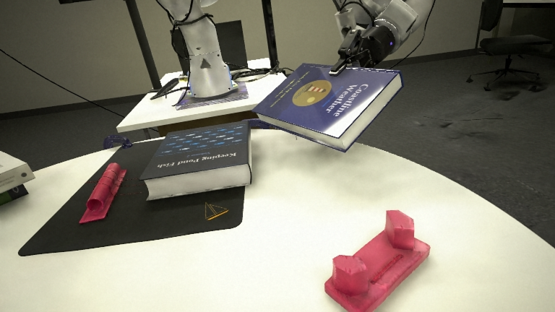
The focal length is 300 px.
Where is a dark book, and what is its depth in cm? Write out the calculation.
Pixel: (202, 158)
Opposite edges: (145, 168), (250, 152)
Size in the image = sqrt((250 - 145)^2 + (168 - 152)^2) = 106 px
Physical size ≈ 21.1 cm
Depth = focal length * physical size / size in the image = 300 * 21.1 / 106 = 59.7 cm
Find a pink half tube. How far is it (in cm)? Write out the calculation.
Pixel: (110, 185)
Opposite edges: (93, 190), (111, 201)
Size in the image = sqrt((111 - 93)^2 + (201 - 190)^2) = 21 px
Physical size ≈ 4.0 cm
Depth = focal length * physical size / size in the image = 300 * 4.0 / 21 = 57.1 cm
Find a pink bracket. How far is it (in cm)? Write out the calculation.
Pixel: (384, 251)
Opposite edges: (336, 301), (414, 224)
Size in the image = sqrt((414 - 336)^2 + (301 - 224)^2) = 110 px
Physical size ≈ 13.0 cm
Depth = focal length * physical size / size in the image = 300 * 13.0 / 110 = 35.5 cm
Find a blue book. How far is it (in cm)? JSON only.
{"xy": [303, 100], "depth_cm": 60.6}
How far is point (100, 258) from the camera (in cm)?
45.4
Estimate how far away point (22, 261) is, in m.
0.47
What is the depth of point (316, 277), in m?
0.37
